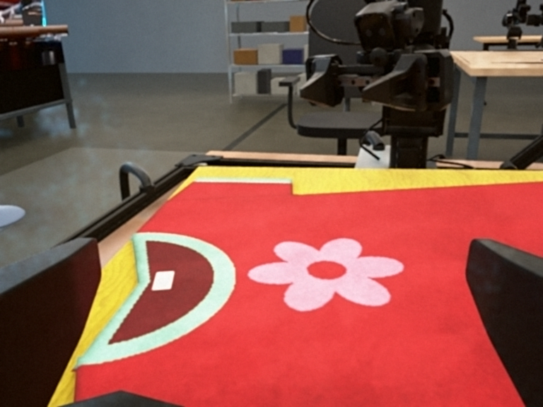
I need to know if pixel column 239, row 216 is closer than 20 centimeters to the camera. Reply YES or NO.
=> NO
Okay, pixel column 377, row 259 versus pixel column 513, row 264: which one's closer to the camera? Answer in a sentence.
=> Looking at pixel column 377, row 259 and pixel column 513, row 264, what sits nearer the lens is pixel column 513, row 264.
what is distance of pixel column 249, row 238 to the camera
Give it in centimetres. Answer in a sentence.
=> Pixel column 249, row 238 sits 38.3 centimeters from the camera.
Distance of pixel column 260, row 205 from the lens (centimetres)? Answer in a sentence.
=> The camera's distance to pixel column 260, row 205 comes out to 45.1 centimeters.
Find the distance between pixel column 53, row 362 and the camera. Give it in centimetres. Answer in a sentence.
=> Along the camera's viewing axis, pixel column 53, row 362 is 8.7 centimeters out.
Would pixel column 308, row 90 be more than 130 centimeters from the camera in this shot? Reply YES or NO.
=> NO
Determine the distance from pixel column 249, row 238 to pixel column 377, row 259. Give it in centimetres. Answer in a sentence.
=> The segment joining pixel column 249, row 238 and pixel column 377, row 259 has a length of 10.1 centimeters.
